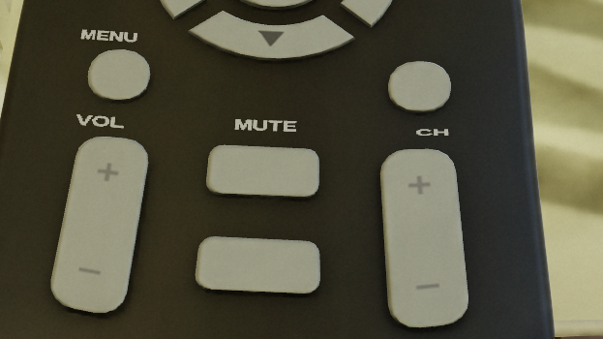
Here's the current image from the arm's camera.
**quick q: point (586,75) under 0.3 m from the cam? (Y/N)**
N

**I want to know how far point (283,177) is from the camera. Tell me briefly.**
Its depth is about 0.107 m.

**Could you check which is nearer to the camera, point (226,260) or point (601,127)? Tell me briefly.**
Point (226,260) is nearer.

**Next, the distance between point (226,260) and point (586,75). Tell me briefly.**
That's roughly 0.495 m.

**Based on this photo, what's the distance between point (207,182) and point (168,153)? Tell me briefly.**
Roughly 0.006 m.

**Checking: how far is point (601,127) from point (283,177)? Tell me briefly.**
They're about 0.469 m apart.

